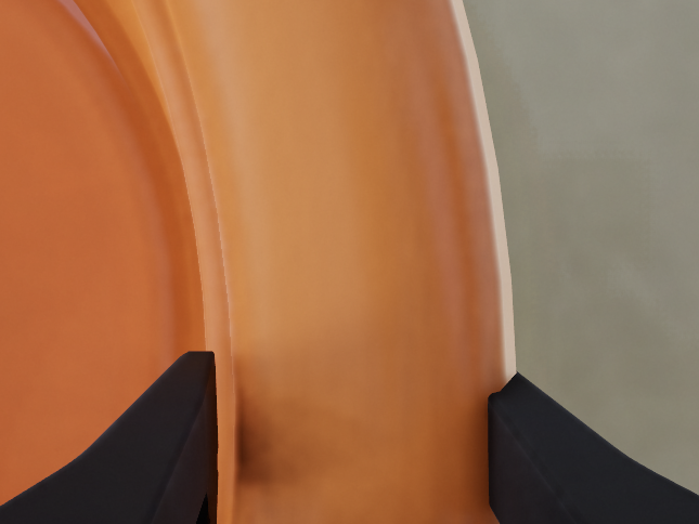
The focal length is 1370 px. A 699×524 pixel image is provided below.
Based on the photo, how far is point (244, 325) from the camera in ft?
0.38

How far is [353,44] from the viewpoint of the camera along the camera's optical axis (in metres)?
0.11

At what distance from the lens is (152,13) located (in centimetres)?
14.8

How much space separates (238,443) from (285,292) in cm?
1.5

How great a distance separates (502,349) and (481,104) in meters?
0.02

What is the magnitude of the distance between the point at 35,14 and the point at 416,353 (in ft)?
0.49

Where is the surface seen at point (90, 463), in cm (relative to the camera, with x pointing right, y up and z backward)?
(-1.8, -1.4, -9.6)

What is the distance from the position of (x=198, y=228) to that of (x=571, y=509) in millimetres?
70

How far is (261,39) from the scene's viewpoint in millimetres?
114

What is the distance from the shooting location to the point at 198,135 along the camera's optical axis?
145mm

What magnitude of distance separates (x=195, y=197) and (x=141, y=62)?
79 millimetres

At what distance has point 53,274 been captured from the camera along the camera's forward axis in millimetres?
239

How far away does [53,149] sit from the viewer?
0.24 metres

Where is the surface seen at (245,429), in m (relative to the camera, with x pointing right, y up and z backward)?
(-0.009, -0.014, -0.117)

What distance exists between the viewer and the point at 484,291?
0.12 metres

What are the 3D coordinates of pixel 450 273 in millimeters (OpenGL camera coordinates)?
(8, -1, -113)

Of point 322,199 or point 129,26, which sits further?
point 129,26

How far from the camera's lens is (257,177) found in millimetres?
115

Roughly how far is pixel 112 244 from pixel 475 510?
0.14 meters
